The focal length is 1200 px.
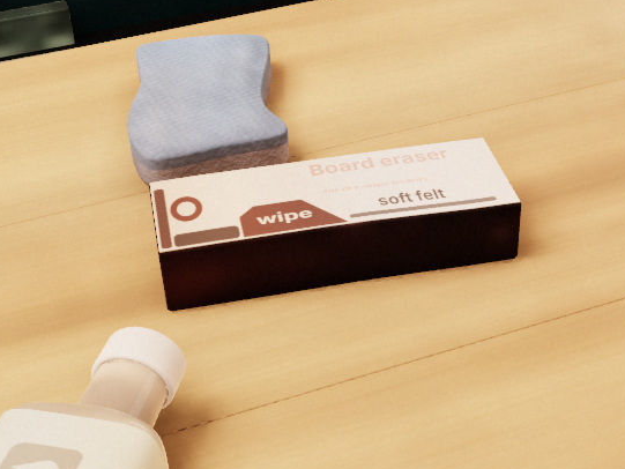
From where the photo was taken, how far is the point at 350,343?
491mm

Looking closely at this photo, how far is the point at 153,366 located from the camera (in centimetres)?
43.4

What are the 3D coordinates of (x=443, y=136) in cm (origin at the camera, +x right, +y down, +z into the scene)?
(6.6, -4.9, 60.4)

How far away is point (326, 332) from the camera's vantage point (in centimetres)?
49.7

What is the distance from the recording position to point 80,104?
64.1 cm

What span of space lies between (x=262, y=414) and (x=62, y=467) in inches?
4.02

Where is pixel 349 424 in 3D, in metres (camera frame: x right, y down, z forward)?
(0.014, 0.072, 0.458)

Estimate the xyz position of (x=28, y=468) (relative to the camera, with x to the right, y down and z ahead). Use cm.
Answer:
(-8.8, 7.2, 38.1)

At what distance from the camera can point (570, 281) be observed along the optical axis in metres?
0.515

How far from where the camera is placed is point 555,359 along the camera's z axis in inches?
18.85

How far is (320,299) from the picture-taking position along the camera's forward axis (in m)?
0.513

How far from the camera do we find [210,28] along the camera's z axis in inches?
27.55

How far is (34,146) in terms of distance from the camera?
61.2 centimetres
